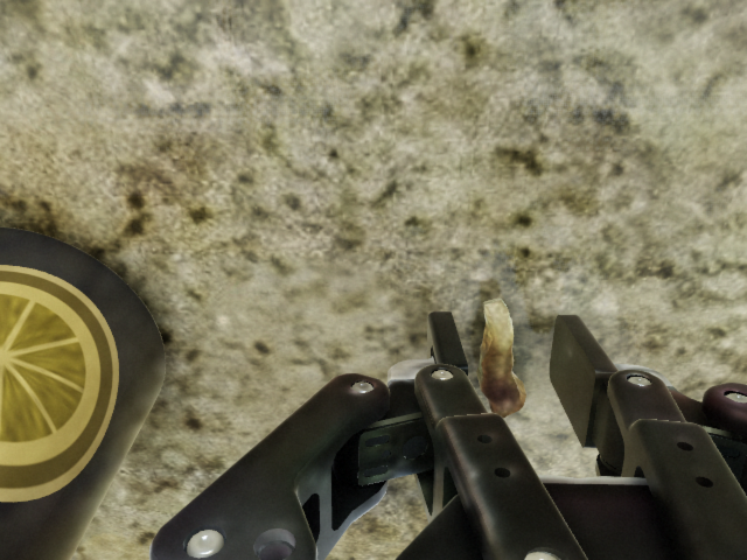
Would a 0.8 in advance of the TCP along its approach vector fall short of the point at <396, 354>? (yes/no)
No
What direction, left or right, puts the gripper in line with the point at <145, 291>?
Left
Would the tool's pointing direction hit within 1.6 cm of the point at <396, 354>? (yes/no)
No
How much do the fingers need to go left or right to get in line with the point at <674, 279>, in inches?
Right 2.0 in
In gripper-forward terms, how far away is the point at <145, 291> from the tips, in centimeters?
About 0.5 cm
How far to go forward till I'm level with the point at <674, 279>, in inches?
About 0.2 in
